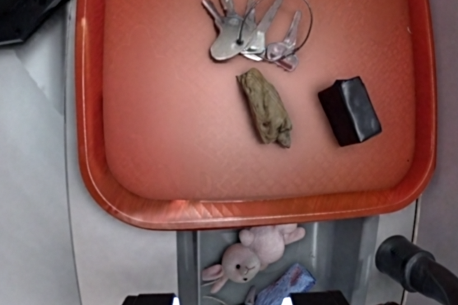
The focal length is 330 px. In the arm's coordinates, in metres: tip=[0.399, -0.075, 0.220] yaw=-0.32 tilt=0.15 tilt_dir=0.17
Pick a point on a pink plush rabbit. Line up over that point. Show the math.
Pink plush rabbit: at (272, 243)
Spot straight below the gripper: (207, 225)
Gap right in the image ≈ 0.060 m
Gap up in the image ≈ -0.014 m
Image right, in the arm's axes = (cos(yaw), sin(yaw)) = (cos(-0.32), sin(-0.32)) = (0.949, -0.315)
Image up, in the arm's axes = (-sin(yaw), cos(yaw)) = (0.315, 0.949)
Move = gap right × image right + gap up × image up = 0.060 × (0.949, -0.315) + (-0.014) × (0.315, 0.949) = (0.053, -0.032) m
New position = tip + move = (0.399, -0.075) + (0.053, -0.032) = (0.452, -0.107) m
Distance to move = √(0.053² + (-0.032)²) = 0.062 m
Lined up before the move (within 0.02 m)? 0.062 ≥ 0.02, so no
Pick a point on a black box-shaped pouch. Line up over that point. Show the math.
Black box-shaped pouch: at (361, 117)
Spot straight below the gripper: (207, 225)
Gap right in the image ≈ 0.101 m
Gap up in the image ≈ 0.104 m
Image right, in the arm's axes = (cos(yaw), sin(yaw)) = (cos(-0.32), sin(-0.32)) = (0.949, -0.315)
Image up, in the arm's axes = (-sin(yaw), cos(yaw)) = (0.315, 0.949)
Move = gap right × image right + gap up × image up = 0.101 × (0.949, -0.315) + 0.104 × (0.315, 0.949) = (0.129, 0.067) m
New position = tip + move = (0.399, -0.075) + (0.129, 0.067) = (0.528, -0.008) m
Distance to move = √(0.129² + 0.067²) = 0.145 m
Lined up before the move (within 0.02 m)? 0.145 ≥ 0.02, so no
